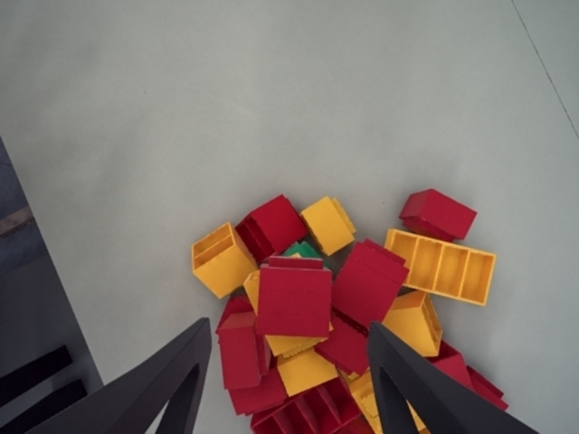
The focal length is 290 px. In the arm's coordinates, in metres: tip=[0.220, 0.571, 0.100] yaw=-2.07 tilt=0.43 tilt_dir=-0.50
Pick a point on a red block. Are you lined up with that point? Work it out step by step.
Red block: pixel (301, 297)
Going straight down, the gripper lands at: (289, 318)
Error right in the image ≈ 0.004 m
Error up in the image ≈ 0.009 m
Image right, in the arm's axes = (cos(yaw), sin(yaw)) = (cos(-2.07), sin(-2.07)) = (-0.479, -0.878)
Image up, in the arm's axes = (-sin(yaw), cos(yaw)) = (0.878, -0.479)
Move = error right · image right + error up · image up = 0.004 · (-0.479, -0.878) + 0.009 · (0.878, -0.479) = (0.006, -0.008) m
Goal = tip + move = (0.220, 0.571) + (0.006, -0.008) = (0.226, 0.563) m
Length of the move = √(0.006² + (-0.008)²) = 0.010 m
Lined up (within 0.02 m)? 0.010 < 0.02, so yes
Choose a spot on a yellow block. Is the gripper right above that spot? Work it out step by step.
Yellow block: pixel (229, 261)
Going straight down, the gripper lands at: (289, 318)
Error right in the image ≈ -0.039 m
Error up in the image ≈ 0.017 m
Image right, in the arm's axes = (cos(yaw), sin(yaw)) = (cos(-2.07), sin(-2.07)) = (-0.479, -0.878)
Image up, in the arm's axes = (-sin(yaw), cos(yaw)) = (0.878, -0.479)
Move = error right · image right + error up · image up = -0.039 · (-0.479, -0.878) + 0.017 · (0.878, -0.479) = (0.034, 0.026) m
Goal = tip + move = (0.220, 0.571) + (0.034, 0.026) = (0.254, 0.597) m
Length of the move = √(0.034² + 0.026²) = 0.043 m
Lined up (within 0.02 m)? 0.043 ≥ 0.02, so no
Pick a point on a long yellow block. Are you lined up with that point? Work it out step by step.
Long yellow block: pixel (431, 264)
Going straight down, the gripper lands at: (289, 318)
Error right in the image ≈ 0.089 m
Error up in the image ≈ 0.018 m
Image right, in the arm's axes = (cos(yaw), sin(yaw)) = (cos(-2.07), sin(-2.07)) = (-0.479, -0.878)
Image up, in the arm's axes = (-sin(yaw), cos(yaw)) = (0.878, -0.479)
Move = error right · image right + error up · image up = 0.089 · (-0.479, -0.878) + 0.018 · (0.878, -0.479) = (-0.027, -0.087) m
Goal = tip + move = (0.220, 0.571) + (-0.027, -0.087) = (0.193, 0.484) m
Length of the move = √((-0.027)² + (-0.087)²) = 0.091 m
Lined up (within 0.02 m)? 0.091 ≥ 0.02, so no
